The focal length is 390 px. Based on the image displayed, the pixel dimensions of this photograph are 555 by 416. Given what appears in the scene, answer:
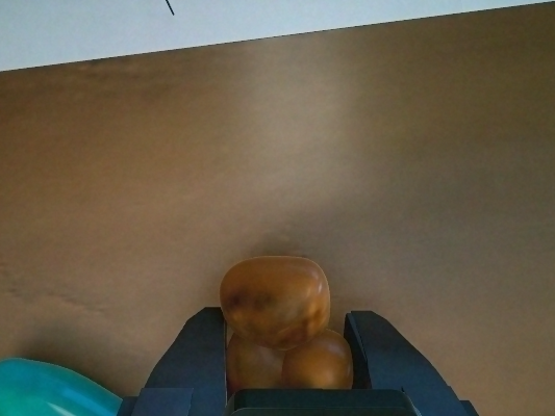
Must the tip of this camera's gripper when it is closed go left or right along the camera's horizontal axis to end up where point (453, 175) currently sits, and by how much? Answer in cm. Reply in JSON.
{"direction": "right", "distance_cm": 6.4}

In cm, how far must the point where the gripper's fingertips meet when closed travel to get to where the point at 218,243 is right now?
4.1

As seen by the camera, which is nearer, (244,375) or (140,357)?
(244,375)

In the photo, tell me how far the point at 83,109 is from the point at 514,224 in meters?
0.17

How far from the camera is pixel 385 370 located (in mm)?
94

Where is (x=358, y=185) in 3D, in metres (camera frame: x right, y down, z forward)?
(0.031, -0.008, 0.150)

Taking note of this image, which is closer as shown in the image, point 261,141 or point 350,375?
point 350,375

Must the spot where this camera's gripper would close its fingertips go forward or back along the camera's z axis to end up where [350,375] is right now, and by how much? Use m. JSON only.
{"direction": "back", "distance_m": 0.018}

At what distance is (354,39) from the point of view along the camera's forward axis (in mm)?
154

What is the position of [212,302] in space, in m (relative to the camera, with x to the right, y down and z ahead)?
(-0.024, 0.035, 0.144)

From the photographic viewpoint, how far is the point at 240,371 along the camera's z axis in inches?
4.42

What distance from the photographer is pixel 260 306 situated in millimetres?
107

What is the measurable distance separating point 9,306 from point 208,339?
89 millimetres

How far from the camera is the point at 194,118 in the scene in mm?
149

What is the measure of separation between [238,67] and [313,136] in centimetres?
4.0

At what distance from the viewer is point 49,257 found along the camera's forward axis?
14.2 centimetres

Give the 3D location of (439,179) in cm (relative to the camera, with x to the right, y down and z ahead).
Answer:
(6.1, -1.1, 15.1)

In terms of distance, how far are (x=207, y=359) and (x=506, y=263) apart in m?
0.12

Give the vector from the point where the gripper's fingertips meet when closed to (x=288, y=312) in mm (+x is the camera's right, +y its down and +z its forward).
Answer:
(1, -13, -22)

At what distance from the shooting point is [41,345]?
0.14m

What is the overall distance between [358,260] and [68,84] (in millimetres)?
130

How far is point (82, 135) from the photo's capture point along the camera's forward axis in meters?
0.15

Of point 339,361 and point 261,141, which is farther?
point 261,141

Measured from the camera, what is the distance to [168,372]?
0.09 m

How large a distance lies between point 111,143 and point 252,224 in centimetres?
6.2
